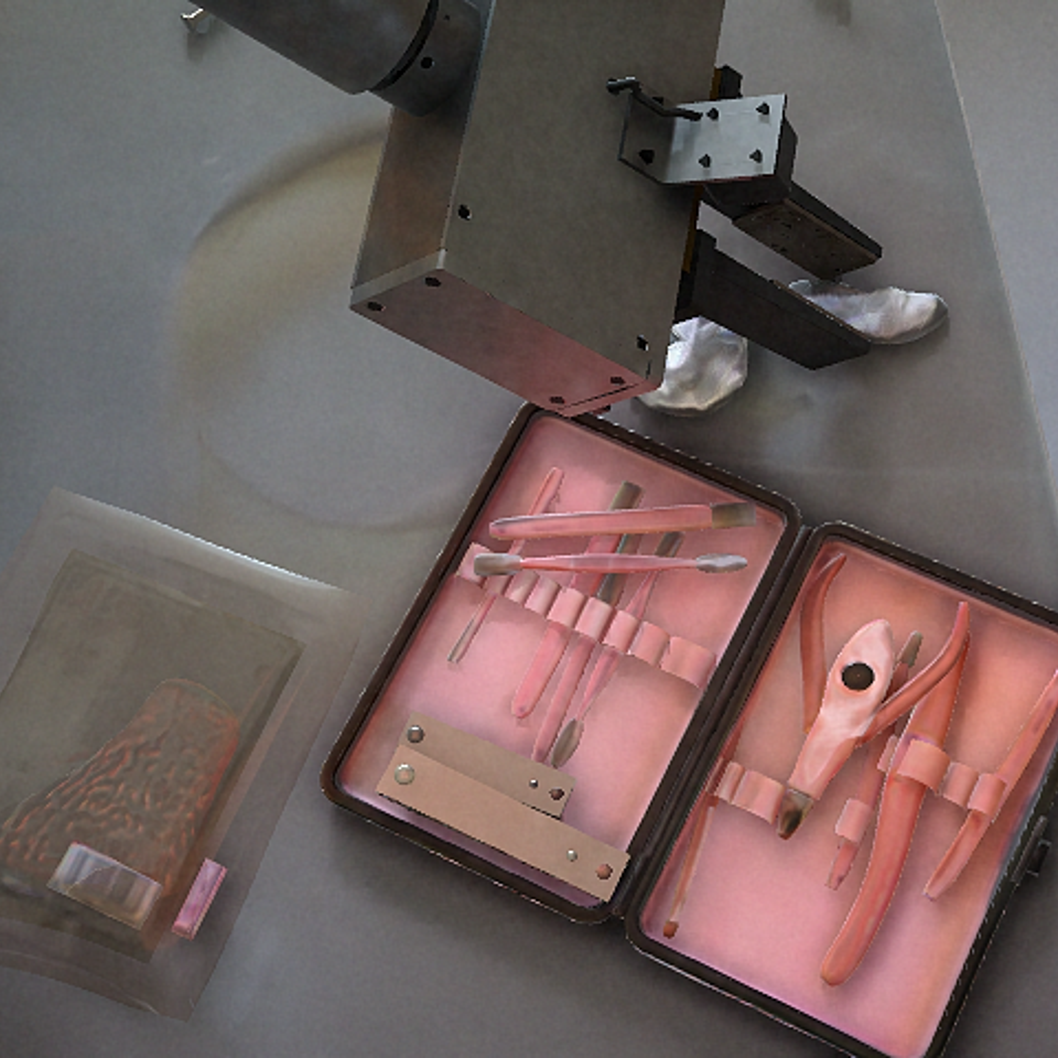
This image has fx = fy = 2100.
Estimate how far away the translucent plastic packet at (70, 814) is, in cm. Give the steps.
Actual size ≈ 14.7 cm
Edges: (3, 967), (193, 537)
Size in the image = √((193 - 3)² + (967 - 537)²) = 470 px
Distance from the camera = focal length · actual size / size in the image = 2100 · 14.7 / 470 = 65.7 cm
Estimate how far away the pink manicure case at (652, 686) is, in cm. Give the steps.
Actual size ≈ 21.2 cm
Edges: (427, 577), (1037, 874)
Size in the image = √((1037 - 427)² + (874 - 577)²) = 678 px
Distance from the camera = focal length · actual size / size in the image = 2100 · 21.2 / 678 = 65.7 cm
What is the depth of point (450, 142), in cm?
57.7
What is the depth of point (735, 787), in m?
0.644
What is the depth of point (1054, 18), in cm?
127.5
